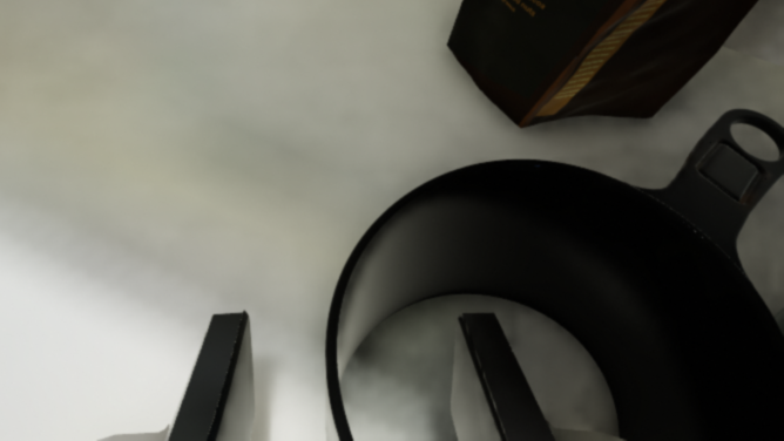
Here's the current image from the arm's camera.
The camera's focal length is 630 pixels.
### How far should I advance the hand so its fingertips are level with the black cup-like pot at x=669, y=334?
0.034 m.

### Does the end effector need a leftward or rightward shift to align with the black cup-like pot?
Right.

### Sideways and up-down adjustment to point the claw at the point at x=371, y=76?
Right by 0.010 m and up by 0.028 m.

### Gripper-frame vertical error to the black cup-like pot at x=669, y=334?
Down by 0.018 m.

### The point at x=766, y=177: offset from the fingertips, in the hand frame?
Right by 0.115 m, up by 0.012 m and forward by 0.065 m.

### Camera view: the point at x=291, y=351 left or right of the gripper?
Left.

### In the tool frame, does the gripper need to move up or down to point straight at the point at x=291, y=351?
Down.

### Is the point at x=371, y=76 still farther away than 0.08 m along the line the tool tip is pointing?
Yes.

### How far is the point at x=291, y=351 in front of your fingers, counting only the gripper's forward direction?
0.041 m.

